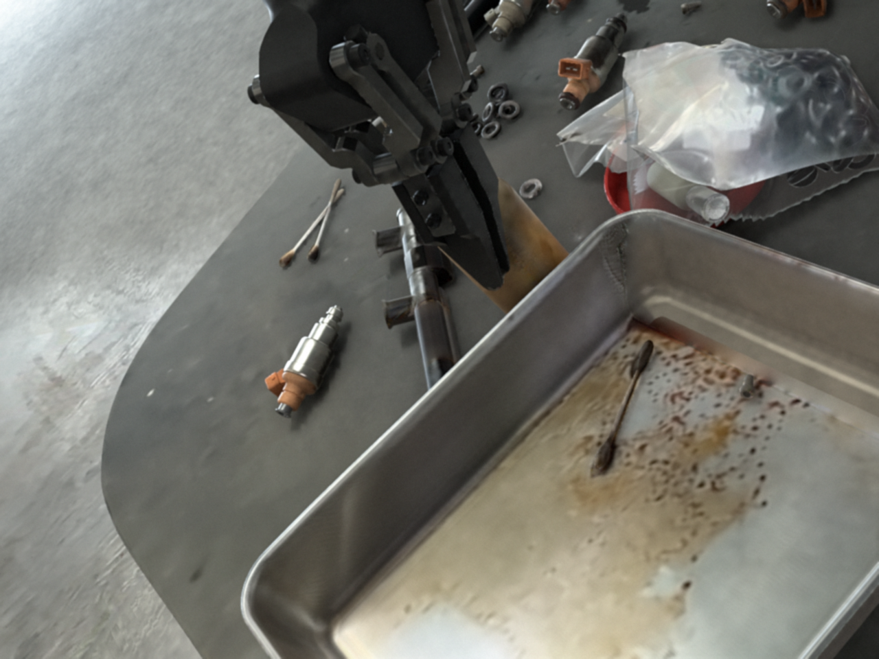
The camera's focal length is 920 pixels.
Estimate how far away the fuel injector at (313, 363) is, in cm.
58.1
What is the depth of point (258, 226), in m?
0.71
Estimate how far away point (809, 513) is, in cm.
35.7
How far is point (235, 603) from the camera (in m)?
0.51
